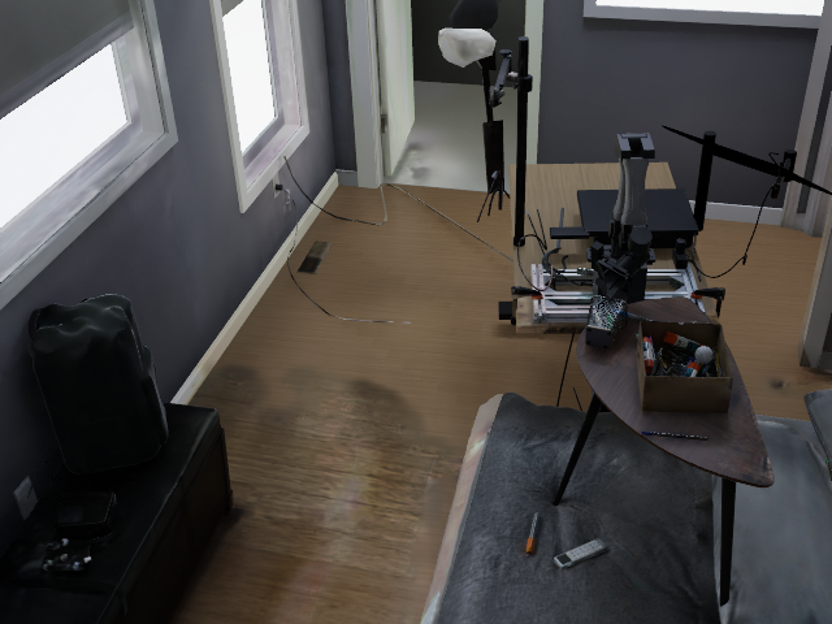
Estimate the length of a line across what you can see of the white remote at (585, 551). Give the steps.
Actual span ≈ 14.2 cm
Edges: (556, 564), (604, 543)
Span in pixels = √((604 - 556)² + (564 - 543)²) = 52 px
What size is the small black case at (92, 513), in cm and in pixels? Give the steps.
Actual span ≈ 15.4 cm
Edges: (57, 515), (114, 512)
Span in pixels = √((114 - 57)² + (515 - 512)²) = 57 px
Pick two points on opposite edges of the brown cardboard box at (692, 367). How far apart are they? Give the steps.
Actual span ≈ 21.8 cm
Edges: (637, 367), (730, 367)
Span in pixels = 730 - 637 = 93 px
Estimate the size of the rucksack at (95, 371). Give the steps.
Actual span ≈ 50.2 cm
Edges: (73, 305), (126, 465)
Span in pixels = √((126 - 73)² + (465 - 305)²) = 169 px
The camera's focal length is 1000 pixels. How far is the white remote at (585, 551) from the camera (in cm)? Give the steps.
Depth = focal length · actual span / span in pixels = 1000 · 14.2 / 52 = 273.1 cm
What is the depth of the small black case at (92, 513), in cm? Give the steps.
Depth = focal length · actual span / span in pixels = 1000 · 15.4 / 57 = 270.2 cm
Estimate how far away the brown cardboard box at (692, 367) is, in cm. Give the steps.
Depth = focal length · actual span / span in pixels = 1000 · 21.8 / 93 = 234.4 cm
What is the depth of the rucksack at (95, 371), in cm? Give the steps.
Depth = focal length · actual span / span in pixels = 1000 · 50.2 / 169 = 297.0 cm
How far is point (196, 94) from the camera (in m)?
3.772
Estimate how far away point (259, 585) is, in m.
3.204
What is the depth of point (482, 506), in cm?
283.3
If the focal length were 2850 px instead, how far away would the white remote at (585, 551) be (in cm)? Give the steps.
Depth = focal length · actual span / span in pixels = 2850 · 14.2 / 52 = 778.3 cm
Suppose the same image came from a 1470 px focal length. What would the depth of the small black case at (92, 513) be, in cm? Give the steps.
Depth = focal length · actual span / span in pixels = 1470 · 15.4 / 57 = 397.2 cm
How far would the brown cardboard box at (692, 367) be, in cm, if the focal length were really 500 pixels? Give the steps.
Depth = focal length · actual span / span in pixels = 500 · 21.8 / 93 = 117.2 cm
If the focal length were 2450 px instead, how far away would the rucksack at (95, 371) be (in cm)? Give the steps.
Depth = focal length · actual span / span in pixels = 2450 · 50.2 / 169 = 727.8 cm
